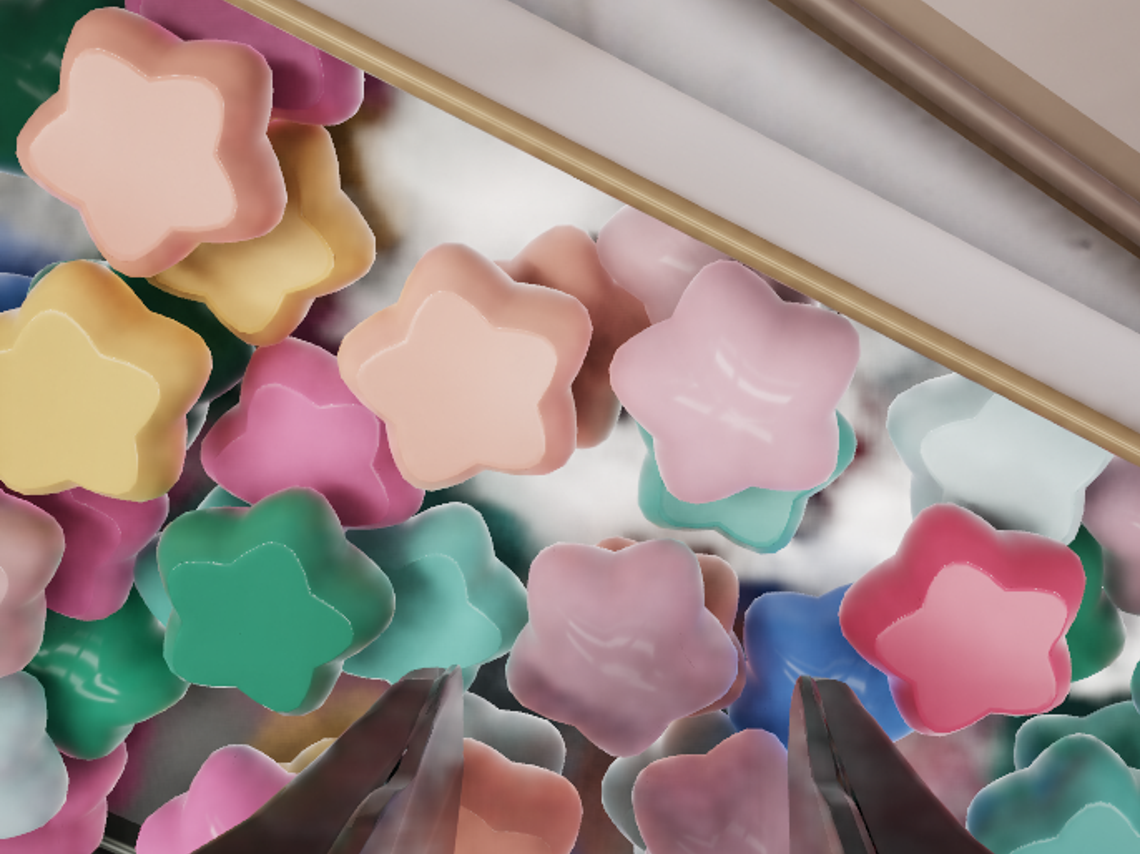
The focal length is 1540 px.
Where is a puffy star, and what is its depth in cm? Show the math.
Pixel: (653, 658)
Opposite edges: (510, 652), (734, 644)
Span in pixels = √((734 − 510)² + (652 − 644)²) = 224 px
Real span ≈ 2.2 cm
Depth = focal length × real span / span in pixels = 1540 × 2.2 / 224 = 15.1 cm
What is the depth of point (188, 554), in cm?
14.5
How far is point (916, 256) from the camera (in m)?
0.136
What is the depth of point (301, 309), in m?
0.153
